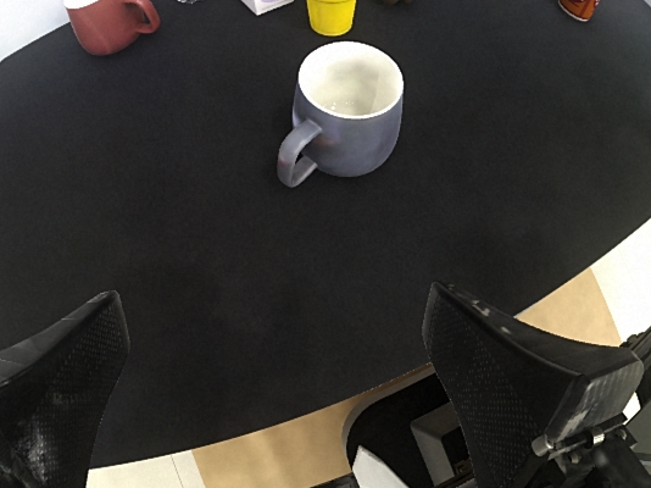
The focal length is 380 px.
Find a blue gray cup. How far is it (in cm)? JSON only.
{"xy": [360, 120], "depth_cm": 25.5}
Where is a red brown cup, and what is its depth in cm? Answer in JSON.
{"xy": [92, 17], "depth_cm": 37.2}
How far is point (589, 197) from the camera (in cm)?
30.2
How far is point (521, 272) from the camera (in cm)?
28.4
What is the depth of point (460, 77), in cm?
37.1
